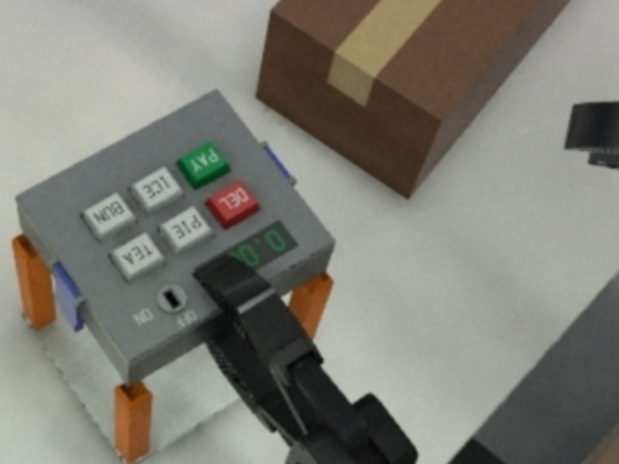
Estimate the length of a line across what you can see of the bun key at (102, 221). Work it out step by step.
Actual span: about 2.8 cm
Opposite edges: (89, 229), (128, 207)
Span in the image = sqrt((128 - 89)^2 + (229 - 207)^2) = 45 px
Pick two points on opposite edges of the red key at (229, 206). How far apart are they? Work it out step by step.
Actual span: about 2.7 cm
Opposite edges: (214, 216), (250, 194)
Span in the image = sqrt((250 - 214)^2 + (216 - 194)^2) = 42 px
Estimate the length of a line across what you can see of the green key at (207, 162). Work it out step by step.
Actual span: about 2.8 cm
Opposite edges: (184, 176), (222, 154)
Span in the image = sqrt((222 - 184)^2 + (176 - 154)^2) = 44 px
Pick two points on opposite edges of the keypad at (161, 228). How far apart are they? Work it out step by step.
Actual span: about 16.9 cm
Opposite edges: (55, 291), (279, 160)
Span in the image = sqrt((279 - 55)^2 + (291 - 160)^2) = 259 px
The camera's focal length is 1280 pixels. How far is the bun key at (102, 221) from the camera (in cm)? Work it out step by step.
Depth = focal length * actual span / span in the image = 1280 * 2.8 / 45 = 79.6 cm
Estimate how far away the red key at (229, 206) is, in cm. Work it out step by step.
Depth = focal length * actual span / span in the image = 1280 * 2.7 / 42 = 82.3 cm
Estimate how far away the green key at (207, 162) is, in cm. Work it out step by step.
Depth = focal length * actual span / span in the image = 1280 * 2.8 / 44 = 81.5 cm
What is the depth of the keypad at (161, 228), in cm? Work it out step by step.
Depth = focal length * actual span / span in the image = 1280 * 16.9 / 259 = 83.5 cm
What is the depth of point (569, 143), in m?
0.729
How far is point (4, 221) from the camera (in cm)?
102.9
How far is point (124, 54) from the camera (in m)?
1.094
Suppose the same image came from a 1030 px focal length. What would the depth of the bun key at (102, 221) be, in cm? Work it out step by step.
Depth = focal length * actual span / span in the image = 1030 * 2.8 / 45 = 64.1 cm
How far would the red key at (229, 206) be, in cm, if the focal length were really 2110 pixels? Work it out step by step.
Depth = focal length * actual span / span in the image = 2110 * 2.7 / 42 = 135.6 cm
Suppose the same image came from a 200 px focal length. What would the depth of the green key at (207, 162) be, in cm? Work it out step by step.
Depth = focal length * actual span / span in the image = 200 * 2.8 / 44 = 12.7 cm
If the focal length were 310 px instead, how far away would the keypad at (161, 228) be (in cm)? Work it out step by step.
Depth = focal length * actual span / span in the image = 310 * 16.9 / 259 = 20.2 cm
